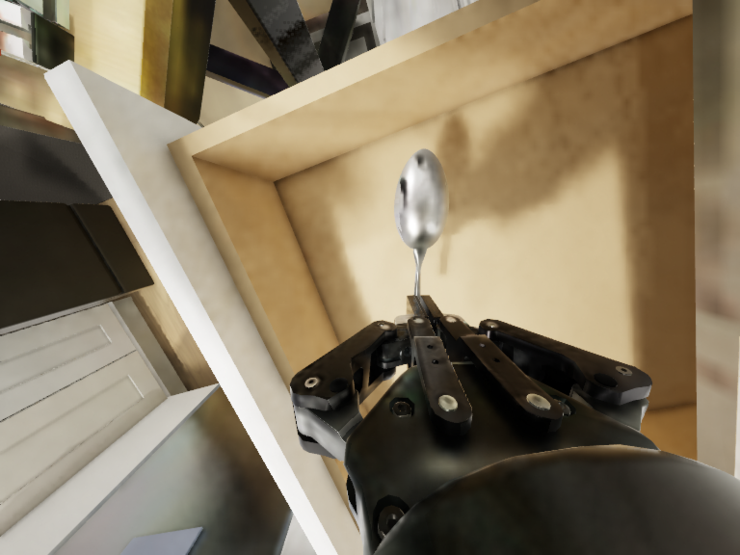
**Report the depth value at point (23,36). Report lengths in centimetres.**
About 20 centimetres.

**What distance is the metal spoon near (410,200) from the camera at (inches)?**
About 5 inches.

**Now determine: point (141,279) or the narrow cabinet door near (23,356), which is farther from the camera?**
Point (141,279).

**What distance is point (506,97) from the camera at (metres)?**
About 0.23 metres.

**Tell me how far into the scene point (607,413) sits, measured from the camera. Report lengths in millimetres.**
About 75 millimetres.

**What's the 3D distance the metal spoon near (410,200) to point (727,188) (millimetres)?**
About 157 millimetres.

